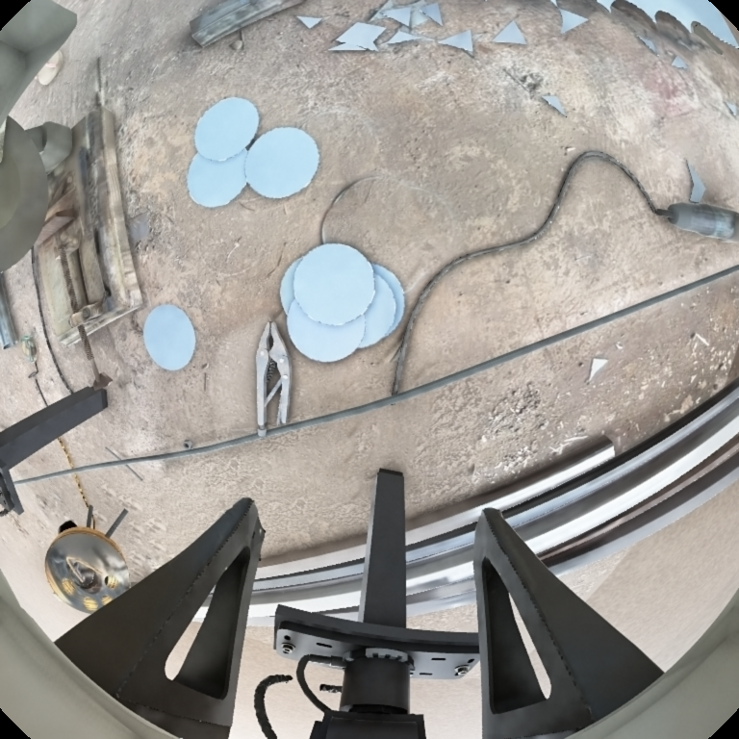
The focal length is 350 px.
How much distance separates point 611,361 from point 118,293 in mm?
825

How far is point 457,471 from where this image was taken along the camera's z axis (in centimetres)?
56.1

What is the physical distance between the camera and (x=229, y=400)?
1.822 feet

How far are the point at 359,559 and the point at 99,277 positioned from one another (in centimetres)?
70.7

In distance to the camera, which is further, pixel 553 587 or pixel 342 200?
pixel 342 200

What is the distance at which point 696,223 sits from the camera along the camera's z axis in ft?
1.160

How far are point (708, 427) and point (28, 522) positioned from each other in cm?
219.4

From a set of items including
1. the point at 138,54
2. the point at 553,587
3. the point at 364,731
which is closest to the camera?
the point at 553,587

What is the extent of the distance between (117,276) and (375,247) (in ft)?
1.388

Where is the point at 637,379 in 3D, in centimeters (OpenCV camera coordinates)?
(48.0, 1.8, 49.0)

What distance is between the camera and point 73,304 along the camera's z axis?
16.35 inches

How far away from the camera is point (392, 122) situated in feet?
1.355

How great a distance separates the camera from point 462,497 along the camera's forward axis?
0.576m

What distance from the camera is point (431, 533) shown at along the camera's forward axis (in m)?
0.563

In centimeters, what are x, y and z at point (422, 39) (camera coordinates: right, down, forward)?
(8.4, -51.7, 36.2)

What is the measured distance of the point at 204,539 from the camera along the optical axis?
0.071m

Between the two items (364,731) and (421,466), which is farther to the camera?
(421,466)
